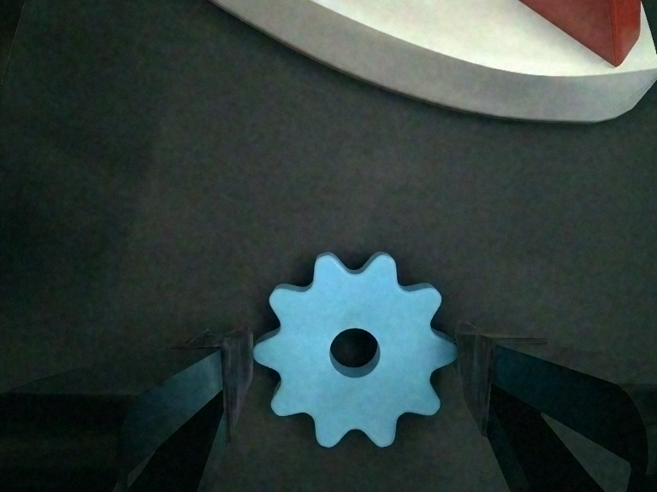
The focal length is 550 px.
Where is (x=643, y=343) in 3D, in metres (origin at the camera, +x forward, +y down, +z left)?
(0.159, 0.028, -0.091)

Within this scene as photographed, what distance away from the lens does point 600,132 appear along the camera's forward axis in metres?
0.15

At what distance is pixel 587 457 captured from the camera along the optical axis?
0.16 metres

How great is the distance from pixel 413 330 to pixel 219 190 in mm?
66

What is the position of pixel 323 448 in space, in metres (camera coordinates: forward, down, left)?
(0.162, 0.060, 0.001)

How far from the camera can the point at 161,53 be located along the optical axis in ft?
0.50

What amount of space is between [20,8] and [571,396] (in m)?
0.17

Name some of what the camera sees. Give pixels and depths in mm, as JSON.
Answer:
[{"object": "light blue gear", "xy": [324, 307], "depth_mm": 144}]

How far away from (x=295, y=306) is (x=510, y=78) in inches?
3.05

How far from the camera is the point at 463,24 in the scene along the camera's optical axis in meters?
0.13

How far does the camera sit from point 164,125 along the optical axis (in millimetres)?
154

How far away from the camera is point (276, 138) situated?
155mm

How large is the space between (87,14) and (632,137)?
6.13 inches

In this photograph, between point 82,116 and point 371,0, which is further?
point 82,116

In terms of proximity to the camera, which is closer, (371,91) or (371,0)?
(371,0)

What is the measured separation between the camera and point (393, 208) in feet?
0.51

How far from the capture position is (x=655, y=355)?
0.16 metres

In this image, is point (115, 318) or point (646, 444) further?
point (115, 318)
